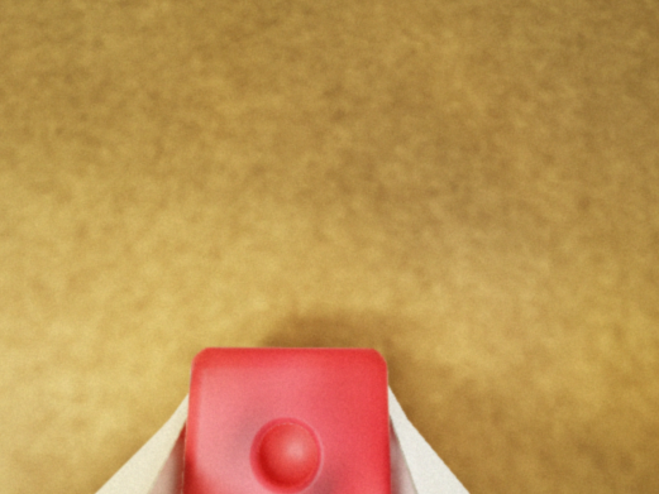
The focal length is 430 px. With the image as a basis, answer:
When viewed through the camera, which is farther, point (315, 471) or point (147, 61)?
point (147, 61)

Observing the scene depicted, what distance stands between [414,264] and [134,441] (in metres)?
0.088

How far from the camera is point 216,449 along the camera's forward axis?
0.217ft

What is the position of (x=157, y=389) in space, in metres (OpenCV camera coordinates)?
(-0.045, 0.037, 0.110)

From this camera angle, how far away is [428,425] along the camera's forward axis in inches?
4.41

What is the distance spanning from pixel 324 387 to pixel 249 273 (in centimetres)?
5.9

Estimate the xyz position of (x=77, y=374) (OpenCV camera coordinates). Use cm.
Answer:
(-6.6, 3.4, 11.0)

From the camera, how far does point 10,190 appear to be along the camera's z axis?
125mm

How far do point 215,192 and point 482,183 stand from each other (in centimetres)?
8.2

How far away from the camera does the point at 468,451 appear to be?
4.36 inches

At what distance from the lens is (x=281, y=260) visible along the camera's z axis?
0.405ft

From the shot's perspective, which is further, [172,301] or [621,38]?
[621,38]

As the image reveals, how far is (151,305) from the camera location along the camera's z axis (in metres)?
0.117

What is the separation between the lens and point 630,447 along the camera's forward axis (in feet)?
0.374

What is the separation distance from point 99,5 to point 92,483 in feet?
0.495

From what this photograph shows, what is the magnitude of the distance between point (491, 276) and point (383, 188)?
1.59 inches

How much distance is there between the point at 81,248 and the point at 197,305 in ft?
0.125

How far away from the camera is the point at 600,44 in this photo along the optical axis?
0.513 ft

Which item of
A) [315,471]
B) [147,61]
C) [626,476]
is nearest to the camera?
[315,471]

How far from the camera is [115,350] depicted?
11.2 cm

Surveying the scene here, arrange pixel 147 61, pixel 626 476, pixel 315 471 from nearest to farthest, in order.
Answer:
1. pixel 315 471
2. pixel 626 476
3. pixel 147 61

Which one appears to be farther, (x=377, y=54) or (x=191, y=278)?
(x=377, y=54)

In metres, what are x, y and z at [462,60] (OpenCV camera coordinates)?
(0.045, -0.064, 0.151)
